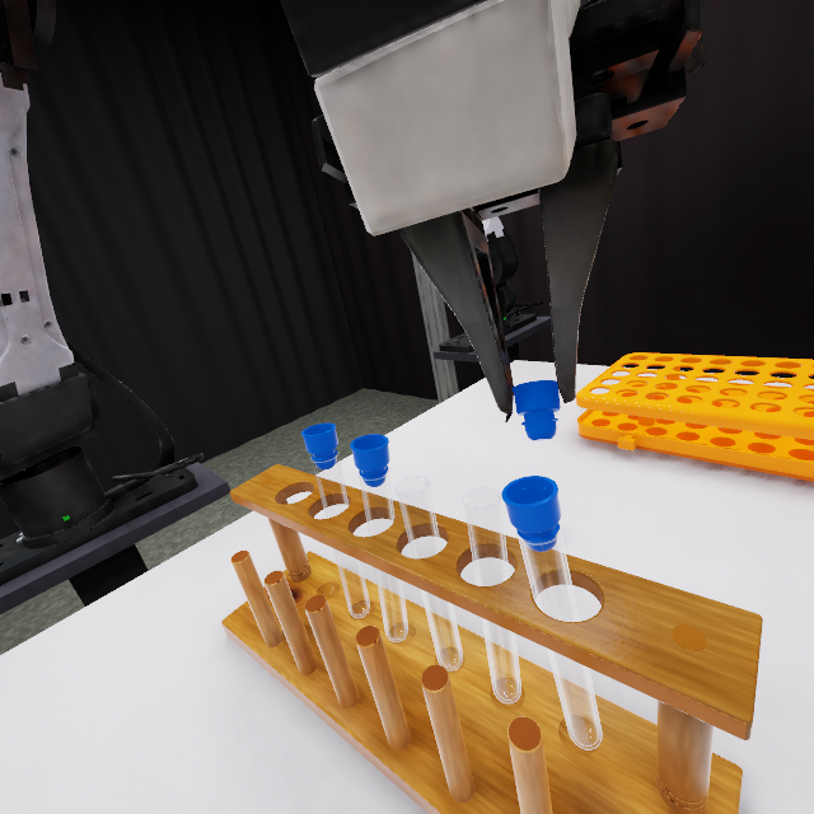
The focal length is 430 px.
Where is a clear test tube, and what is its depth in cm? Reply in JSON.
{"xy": [420, 508], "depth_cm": 16.6}
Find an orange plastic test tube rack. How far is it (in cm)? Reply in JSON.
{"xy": [729, 415], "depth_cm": 29.6}
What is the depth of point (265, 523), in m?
0.37
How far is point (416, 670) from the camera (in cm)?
20.1
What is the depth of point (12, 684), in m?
0.26
